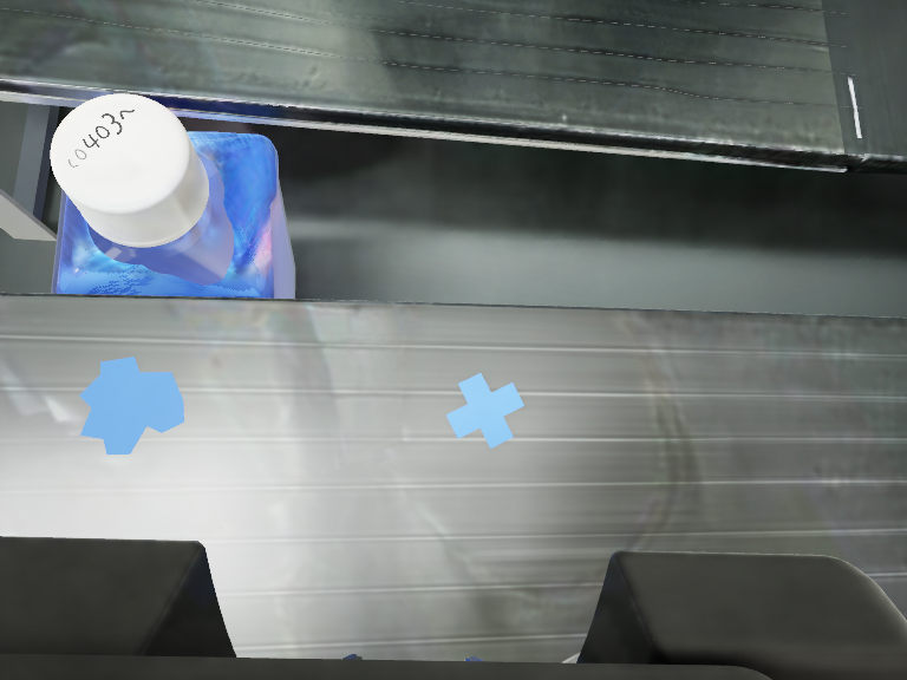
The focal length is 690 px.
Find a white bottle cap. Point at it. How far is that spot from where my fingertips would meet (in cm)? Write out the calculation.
Where the fingertips would meet: pixel (413, 672), depth ≈ 15.2 cm
White bottle cap: pixel (150, 184), depth ≈ 19.9 cm
Ahead = object depth - fingertip depth = 19.9 - 15.2 = 4.7 cm
Right of the fingertips ≈ -7.9 cm
Down from the fingertips ≈ -11.8 cm
Total distance = √(ahead² + right² + down²) = √(4.7² + (-7.9)² + (-11.8)²) = 15.0 cm
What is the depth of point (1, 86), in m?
0.238
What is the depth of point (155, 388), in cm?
21.6
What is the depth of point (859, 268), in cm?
45.2
